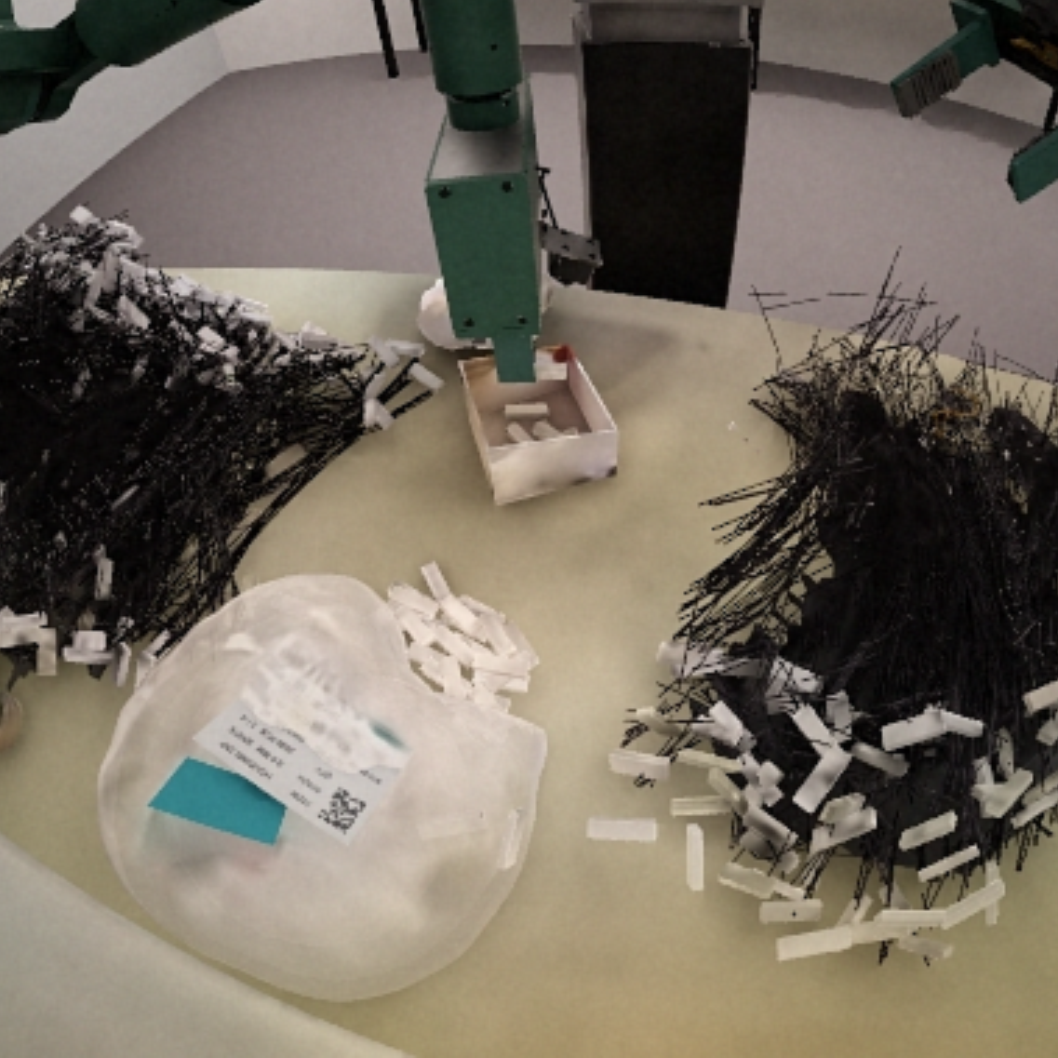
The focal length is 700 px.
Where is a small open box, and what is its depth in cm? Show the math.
Location: (598, 445)
Endpoints: (474, 434), (602, 402)
Span in the image = sqrt((602 - 474)^2 + (434 - 402)^2) = 132 px
True span: about 9.3 cm
Depth = focal length * true span / span in the image = 700 * 9.3 / 132 = 49.3 cm
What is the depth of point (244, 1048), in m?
0.203
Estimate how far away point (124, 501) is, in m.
0.510
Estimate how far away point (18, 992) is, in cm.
14.8
